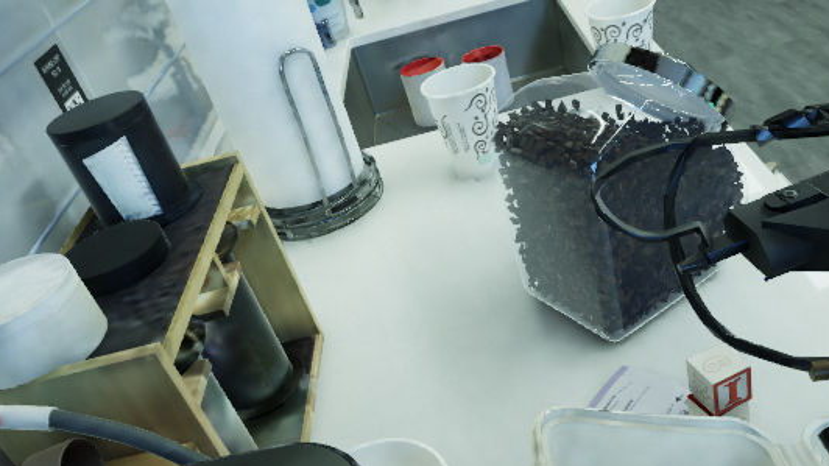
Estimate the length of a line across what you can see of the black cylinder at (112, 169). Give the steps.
Physical size ≈ 6.6 cm
Edge pixels: (79, 185), (168, 143)
Size in the image = √((168 - 79)² + (185 - 143)²) = 98 px
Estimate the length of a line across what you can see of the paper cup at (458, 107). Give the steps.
Physical size ≈ 13.3 cm
Edge pixels: (457, 65), (462, 177)
Size in the image = √((462 - 457)² + (177 - 65)²) = 112 px
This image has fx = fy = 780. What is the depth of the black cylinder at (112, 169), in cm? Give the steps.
Distance from the camera = focal length · physical size / size in the image = 780 · 6.6 / 98 = 52.5 cm
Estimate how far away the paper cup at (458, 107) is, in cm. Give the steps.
Distance from the camera = focal length · physical size / size in the image = 780 · 13.3 / 112 = 92.6 cm
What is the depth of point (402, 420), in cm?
62.8
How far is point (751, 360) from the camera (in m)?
0.594
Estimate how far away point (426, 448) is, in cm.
43.6
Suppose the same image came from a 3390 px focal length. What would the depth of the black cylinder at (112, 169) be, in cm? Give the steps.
Distance from the camera = focal length · physical size / size in the image = 3390 · 6.6 / 98 = 228.3 cm
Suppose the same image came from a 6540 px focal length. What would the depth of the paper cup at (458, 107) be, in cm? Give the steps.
Distance from the camera = focal length · physical size / size in the image = 6540 · 13.3 / 112 = 776.6 cm
